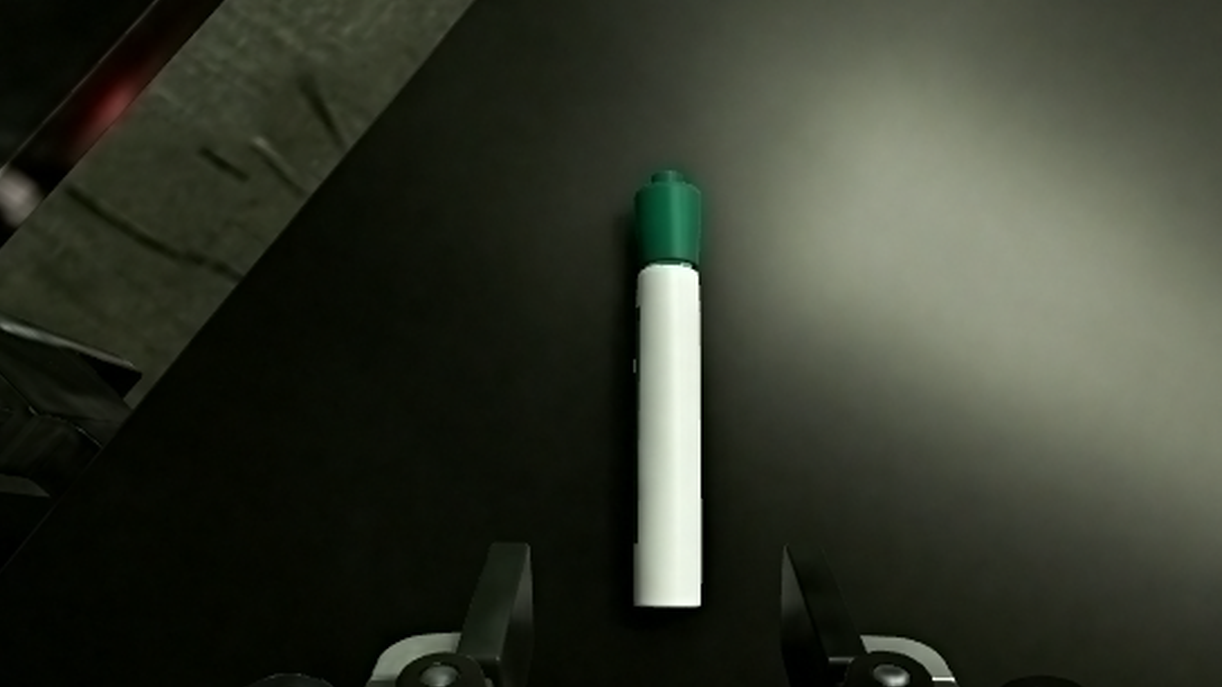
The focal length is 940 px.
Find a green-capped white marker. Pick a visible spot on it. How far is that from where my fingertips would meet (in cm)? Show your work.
Where the fingertips would meet: pixel (656, 587), depth ≈ 17.5 cm
Green-capped white marker: pixel (670, 463), depth ≈ 24.5 cm
Ahead = object depth − fingertip depth = 24.5 − 17.5 = 7.0 cm
Right of the fingertips ≈ 0.5 cm
Down from the fingertips ≈ -1.3 cm
Straight-line distance = √(ahead² + right² + down²) = √(7.0² + 0.5² + (-1.3)²) = 7.1 cm
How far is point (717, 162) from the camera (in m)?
0.287
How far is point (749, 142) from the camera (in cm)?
28.9
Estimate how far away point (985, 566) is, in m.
0.255
